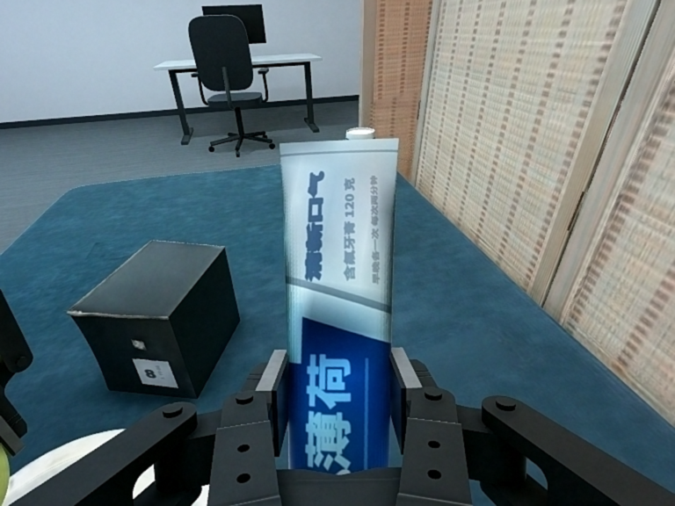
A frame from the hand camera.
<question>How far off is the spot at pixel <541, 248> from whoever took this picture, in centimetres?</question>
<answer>44.7 cm</answer>
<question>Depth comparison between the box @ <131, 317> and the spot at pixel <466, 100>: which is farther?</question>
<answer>The spot at pixel <466, 100></answer>
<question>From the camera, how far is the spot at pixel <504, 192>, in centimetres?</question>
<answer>51.6 cm</answer>
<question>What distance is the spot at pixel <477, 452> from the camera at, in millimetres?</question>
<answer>99 mm</answer>
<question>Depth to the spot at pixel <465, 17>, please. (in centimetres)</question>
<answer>58.6 cm</answer>
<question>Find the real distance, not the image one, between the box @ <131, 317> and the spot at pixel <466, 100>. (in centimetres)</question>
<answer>56.5 cm</answer>
